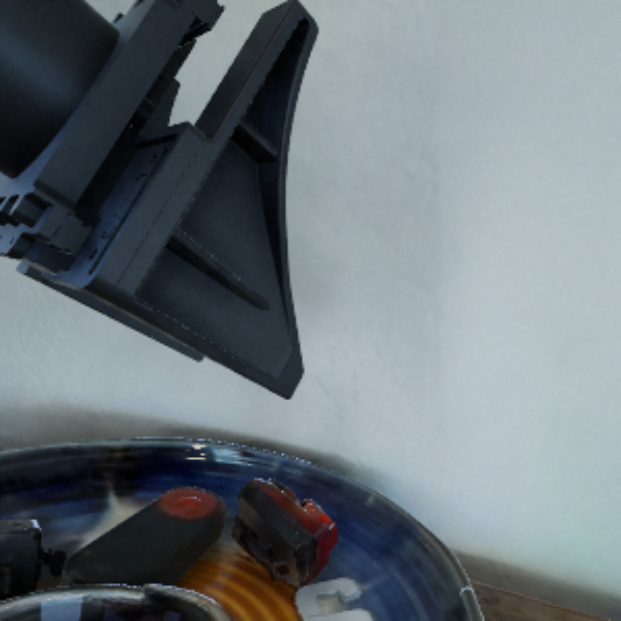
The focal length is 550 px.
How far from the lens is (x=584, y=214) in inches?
11.02

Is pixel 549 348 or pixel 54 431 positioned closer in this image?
pixel 549 348

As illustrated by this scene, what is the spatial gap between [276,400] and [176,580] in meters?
0.12

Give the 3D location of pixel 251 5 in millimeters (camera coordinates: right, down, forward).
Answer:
(-29, -175, 346)

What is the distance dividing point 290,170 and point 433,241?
0.315 ft

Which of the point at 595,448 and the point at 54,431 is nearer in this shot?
the point at 595,448

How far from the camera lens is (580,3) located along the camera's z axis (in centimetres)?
27.7

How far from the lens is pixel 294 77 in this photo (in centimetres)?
16.8

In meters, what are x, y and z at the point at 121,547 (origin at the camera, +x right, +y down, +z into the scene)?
(-0.083, 0.109, 0.260)

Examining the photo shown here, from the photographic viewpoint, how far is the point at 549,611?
285 millimetres

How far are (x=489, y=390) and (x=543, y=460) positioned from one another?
0.05 meters

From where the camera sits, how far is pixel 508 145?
294 mm

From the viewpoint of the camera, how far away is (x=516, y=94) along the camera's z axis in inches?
11.45

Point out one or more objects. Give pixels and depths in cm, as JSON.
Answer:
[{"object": "white hook", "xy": [317, 590], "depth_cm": 26.5}]

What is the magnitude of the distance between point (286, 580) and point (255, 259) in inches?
7.03

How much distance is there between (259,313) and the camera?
19.1 cm

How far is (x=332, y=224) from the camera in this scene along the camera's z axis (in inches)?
13.17
